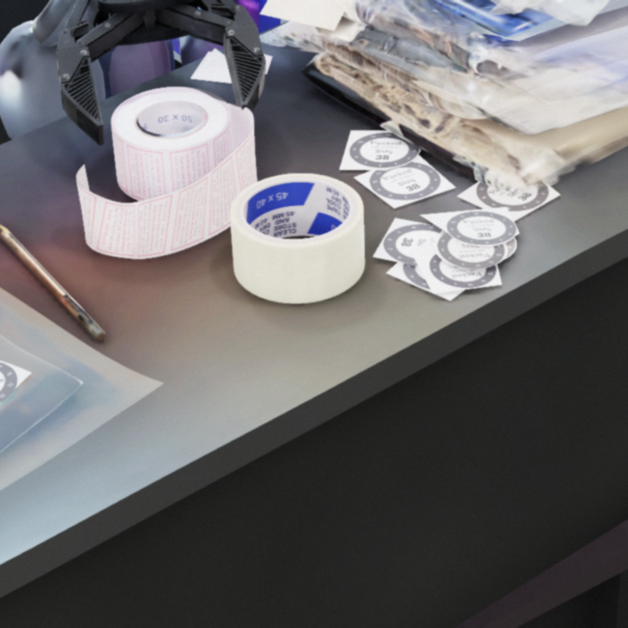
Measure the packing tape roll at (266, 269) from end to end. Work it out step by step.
True size: about 9.0 cm
Edge pixels: (231, 240), (363, 236)
Size in the image = sqrt((363 - 231)^2 + (240 - 236)^2) = 132 px
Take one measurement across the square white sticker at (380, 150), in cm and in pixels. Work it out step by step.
True size: about 5.7 cm
Edge pixels: (345, 150), (421, 150)
Size in the image = 421 - 345 = 76 px
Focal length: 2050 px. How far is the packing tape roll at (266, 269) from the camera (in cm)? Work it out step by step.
Distance from the camera = focal length * true size / size in the image = 2050 * 9.0 / 132 = 139.8 cm
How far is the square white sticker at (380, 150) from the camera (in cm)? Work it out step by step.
Distance from the camera = focal length * true size / size in the image = 2050 * 5.7 / 76 = 153.8 cm
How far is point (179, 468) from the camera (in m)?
1.27
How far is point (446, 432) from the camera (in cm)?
148.9
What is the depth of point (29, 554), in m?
1.22
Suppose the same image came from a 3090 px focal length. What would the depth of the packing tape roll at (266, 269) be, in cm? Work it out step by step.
Distance from the camera = focal length * true size / size in the image = 3090 * 9.0 / 132 = 210.7 cm
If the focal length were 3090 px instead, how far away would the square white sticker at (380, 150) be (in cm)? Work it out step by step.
Distance from the camera = focal length * true size / size in the image = 3090 * 5.7 / 76 = 231.8 cm
